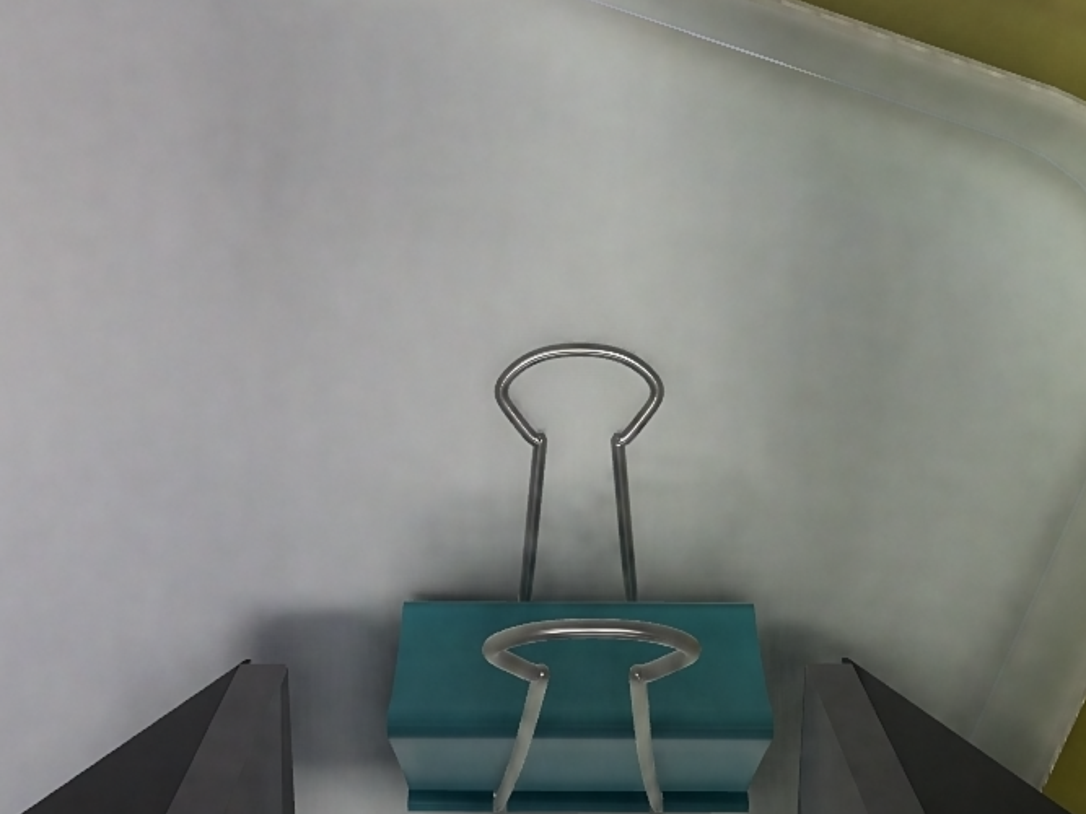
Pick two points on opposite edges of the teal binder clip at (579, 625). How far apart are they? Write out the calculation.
True size: about 7.0 cm
Opposite edges: (579, 812), (581, 341)
Size in the image = sqrt((581 - 579)^2 + (812 - 341)^2) = 471 px
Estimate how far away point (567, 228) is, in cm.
16.7
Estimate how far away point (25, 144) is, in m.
0.165
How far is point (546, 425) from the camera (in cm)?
17.3
